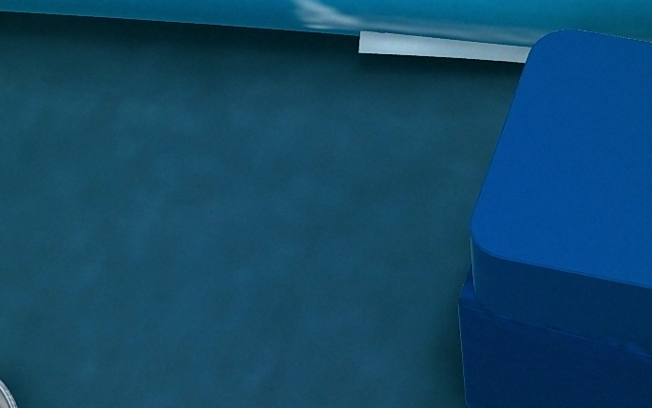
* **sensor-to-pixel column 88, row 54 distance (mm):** 585
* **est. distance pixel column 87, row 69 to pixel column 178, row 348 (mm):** 87
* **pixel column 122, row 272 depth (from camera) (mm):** 543
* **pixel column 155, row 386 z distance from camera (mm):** 523
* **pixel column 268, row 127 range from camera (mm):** 566
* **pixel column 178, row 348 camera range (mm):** 529
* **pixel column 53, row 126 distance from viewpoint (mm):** 572
